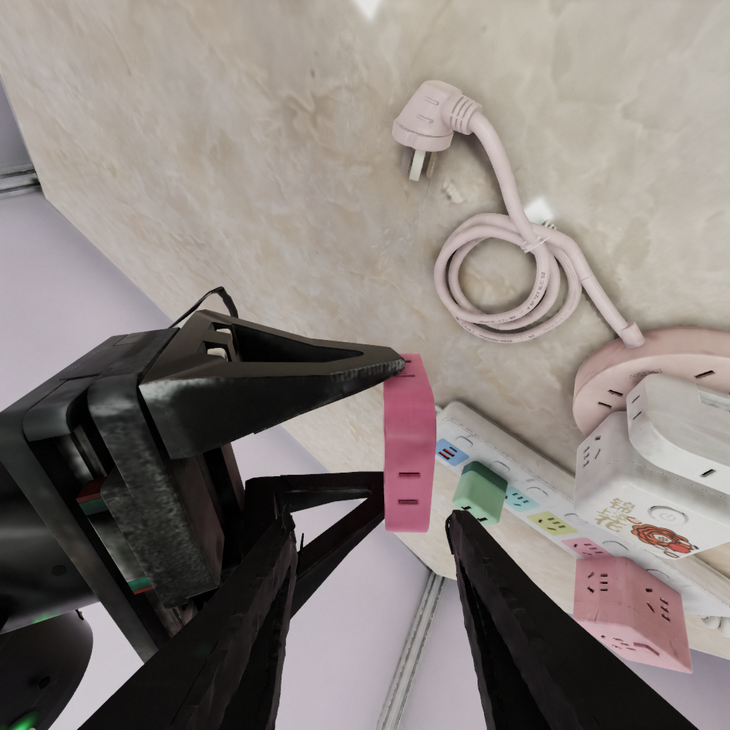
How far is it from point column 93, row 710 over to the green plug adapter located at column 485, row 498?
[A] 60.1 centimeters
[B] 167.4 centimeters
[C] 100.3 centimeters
A

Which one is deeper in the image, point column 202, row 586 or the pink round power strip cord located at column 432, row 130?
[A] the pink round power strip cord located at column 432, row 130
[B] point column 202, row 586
A

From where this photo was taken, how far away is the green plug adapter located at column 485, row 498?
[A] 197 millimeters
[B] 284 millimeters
B

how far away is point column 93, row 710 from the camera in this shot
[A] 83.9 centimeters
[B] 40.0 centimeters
B

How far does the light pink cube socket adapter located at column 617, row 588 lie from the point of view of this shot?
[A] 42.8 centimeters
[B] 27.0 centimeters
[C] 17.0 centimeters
B

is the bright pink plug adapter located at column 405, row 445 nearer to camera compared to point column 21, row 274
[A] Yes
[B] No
A

